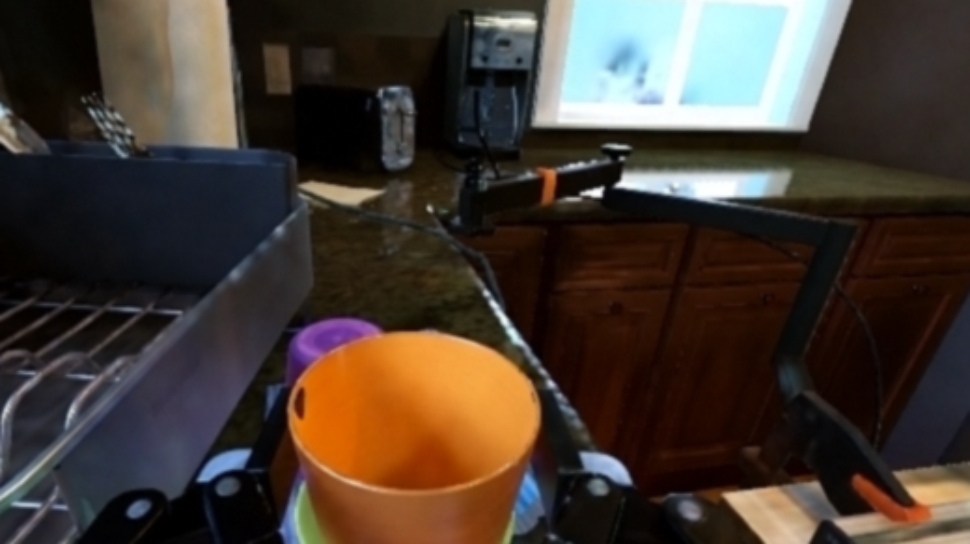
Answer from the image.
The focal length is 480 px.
Determine the length of the toaster. Answer in cm. Leave out the unit.
28.4

How wide must the gripper open to fit around the toaster? Answer in cm. Leave out the unit.
17.8

What distance separates the cutlery box at (133, 213) from the toaster at (359, 118)? Answer in cm. Leave out the unit.
70.5

